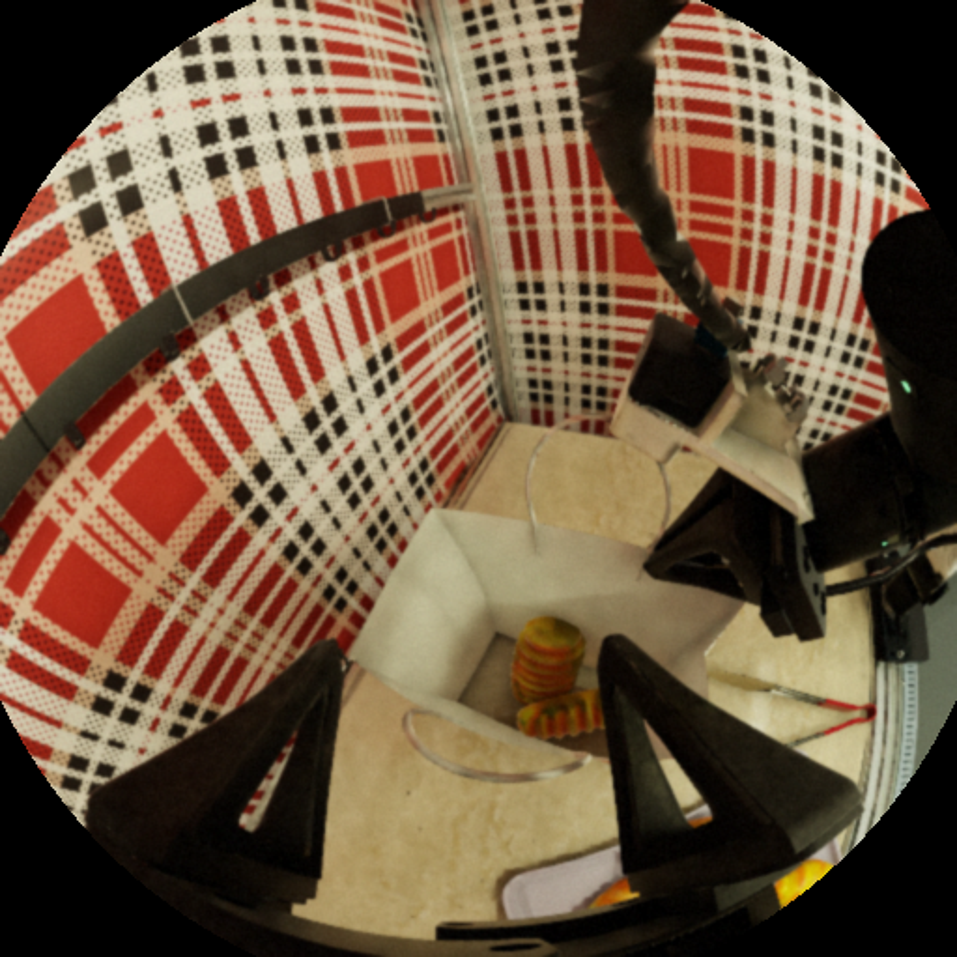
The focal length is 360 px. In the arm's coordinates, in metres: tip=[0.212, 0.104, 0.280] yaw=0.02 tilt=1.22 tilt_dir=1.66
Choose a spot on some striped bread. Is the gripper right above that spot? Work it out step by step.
Striped bread: pixel (533, 677)
Spot straight below the gripper: (526, 730)
Gap right in the image: about 0.012 m
Gap up in the image: about 0.051 m
Image right, in the arm's axes = (cos(yaw), sin(yaw)) = (cos(0.02), sin(0.02)) = (1.000, 0.020)
Image up, in the arm's axes = (-sin(yaw), cos(yaw)) = (-0.020, 1.000)
Move = gap right * image right + gap up * image up = 0.012 * (1.000, 0.020) + 0.051 * (-0.020, 1.000) = (0.011, 0.051) m
New position = tip + move = (0.212, 0.104) + (0.011, 0.051) = (0.223, 0.155) m
Distance to move = sqrt(0.011^2 + 0.051^2) = 0.052 m
Lined up (within 0.02 m)? 0.052 >= 0.02, so no
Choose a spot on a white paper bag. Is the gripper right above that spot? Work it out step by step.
White paper bag: pixel (451, 565)
Spot straight below the gripper: (526, 730)
Gap right in the image: about -0.045 m
Gap up in the image: about 0.124 m
Image right, in the arm's axes = (cos(yaw), sin(yaw)) = (cos(0.02), sin(0.02)) = (1.000, 0.020)
Image up, in the arm's axes = (-sin(yaw), cos(yaw)) = (-0.020, 1.000)
Move = gap right * image right + gap up * image up = -0.045 * (1.000, 0.020) + 0.124 * (-0.020, 1.000) = (-0.047, 0.123) m
New position = tip + move = (0.212, 0.104) + (-0.047, 0.123) = (0.165, 0.227) m
Distance to move = sqrt((-0.047)^2 + 0.123^2) = 0.132 m
Lined up (within 0.02 m)? 0.132 >= 0.02, so no
